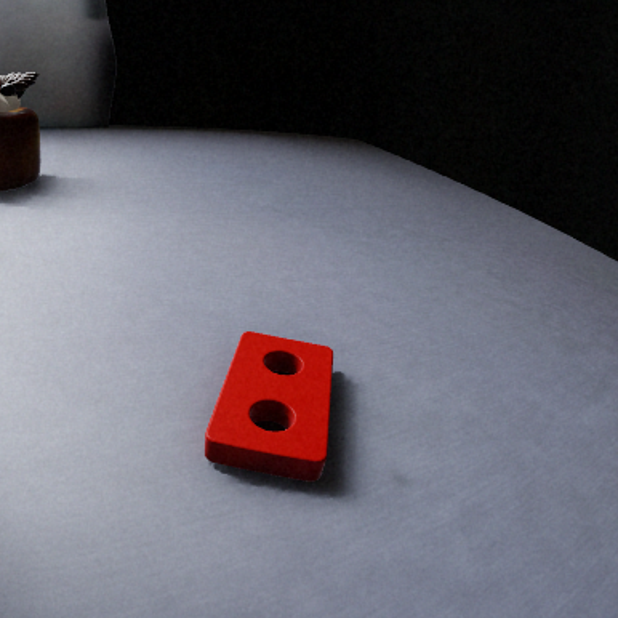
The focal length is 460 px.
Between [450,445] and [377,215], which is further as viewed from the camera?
[377,215]

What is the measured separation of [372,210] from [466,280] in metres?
0.090

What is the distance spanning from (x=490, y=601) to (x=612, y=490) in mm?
53

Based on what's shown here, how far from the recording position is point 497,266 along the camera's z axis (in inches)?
8.91

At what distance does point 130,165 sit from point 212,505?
0.251 m

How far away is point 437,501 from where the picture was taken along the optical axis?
0.094 meters

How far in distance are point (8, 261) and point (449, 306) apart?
17.0 centimetres

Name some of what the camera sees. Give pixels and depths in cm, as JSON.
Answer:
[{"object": "red block", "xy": [228, 437], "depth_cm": 9.2}]

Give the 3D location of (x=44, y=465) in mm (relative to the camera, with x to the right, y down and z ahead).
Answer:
(-54, 34, 82)

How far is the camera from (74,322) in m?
0.126

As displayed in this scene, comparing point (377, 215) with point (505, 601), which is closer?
point (505, 601)

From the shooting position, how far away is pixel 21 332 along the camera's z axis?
0.116 meters

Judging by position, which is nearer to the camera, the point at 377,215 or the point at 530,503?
the point at 530,503

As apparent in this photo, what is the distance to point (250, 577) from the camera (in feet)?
0.239

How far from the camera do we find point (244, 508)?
0.282 feet

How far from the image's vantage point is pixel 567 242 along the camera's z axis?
0.974 feet

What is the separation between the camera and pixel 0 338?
4.38 inches

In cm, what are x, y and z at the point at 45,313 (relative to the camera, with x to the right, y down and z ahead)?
(-8.0, 0.3, 12.7)
